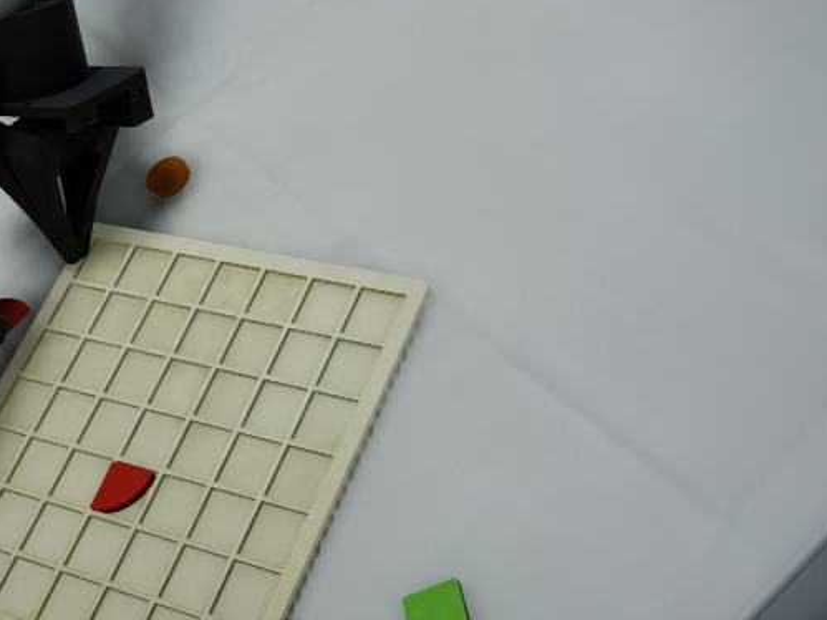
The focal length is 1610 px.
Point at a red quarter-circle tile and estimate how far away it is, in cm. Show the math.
Position in the image: (116, 498)
Opposite edges: (112, 513), (135, 467)
Apparent size = √((135 - 112)² + (513 - 467)²) = 51 px
Physical size ≈ 2.4 cm
Depth = focal length · physical size / apparent size = 1610 · 2.4 / 51 = 75.8 cm
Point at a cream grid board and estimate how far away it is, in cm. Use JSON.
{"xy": [105, 367], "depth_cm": 83.7}
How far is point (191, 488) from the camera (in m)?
0.768
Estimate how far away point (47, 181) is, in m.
0.836
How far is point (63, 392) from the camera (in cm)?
83.9
